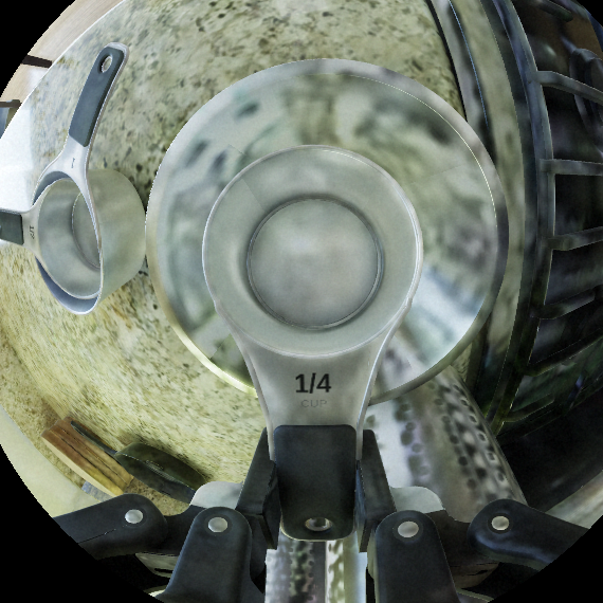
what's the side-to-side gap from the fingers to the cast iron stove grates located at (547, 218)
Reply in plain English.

Looks like 12.6 centimetres to the right.

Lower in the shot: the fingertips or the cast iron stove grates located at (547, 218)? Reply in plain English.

In the shot, the fingertips appear lower than the cast iron stove grates located at (547, 218).

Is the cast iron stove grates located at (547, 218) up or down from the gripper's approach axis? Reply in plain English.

In the gripper's own frame, pointing straight at the cast iron stove grates located at (547, 218) requires the gripper to move up.

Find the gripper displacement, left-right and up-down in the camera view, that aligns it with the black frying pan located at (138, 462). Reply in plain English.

Go 29.7 centimetres to the left and 24.6 centimetres down.

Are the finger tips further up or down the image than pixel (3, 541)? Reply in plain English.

The finger tips are further up in the image.

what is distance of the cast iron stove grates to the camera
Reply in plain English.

Looks like 10.1 centimetres.

